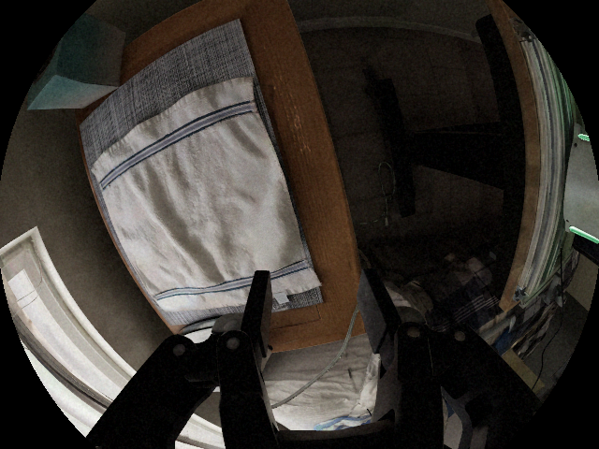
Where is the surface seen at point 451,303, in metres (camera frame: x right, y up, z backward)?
(0.511, -0.266, -0.535)

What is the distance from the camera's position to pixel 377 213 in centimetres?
94.1

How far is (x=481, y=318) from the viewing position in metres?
0.455

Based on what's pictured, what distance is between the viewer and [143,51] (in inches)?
6.61

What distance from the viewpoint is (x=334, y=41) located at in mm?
641

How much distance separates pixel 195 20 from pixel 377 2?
28.90 inches

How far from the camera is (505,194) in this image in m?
0.251

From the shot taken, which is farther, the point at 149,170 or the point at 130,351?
the point at 130,351

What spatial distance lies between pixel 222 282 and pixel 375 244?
823mm

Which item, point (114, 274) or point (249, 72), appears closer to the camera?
point (249, 72)

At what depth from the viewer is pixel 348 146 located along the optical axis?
82.4 centimetres

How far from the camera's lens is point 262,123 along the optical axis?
0.222 metres

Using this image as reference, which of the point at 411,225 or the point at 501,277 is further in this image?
the point at 411,225

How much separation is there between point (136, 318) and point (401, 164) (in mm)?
989

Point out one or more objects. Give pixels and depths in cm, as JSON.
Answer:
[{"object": "tissue box", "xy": [111, 85], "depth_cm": 16.7}, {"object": "grey woven placemat", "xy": [172, 68], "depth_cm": 18.8}, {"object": "white cloth", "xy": [240, 220], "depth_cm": 26.7}]

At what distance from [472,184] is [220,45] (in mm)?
1300

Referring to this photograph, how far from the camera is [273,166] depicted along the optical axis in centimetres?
23.9

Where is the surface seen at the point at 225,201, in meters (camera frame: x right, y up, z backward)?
(-0.096, 0.030, -0.256)
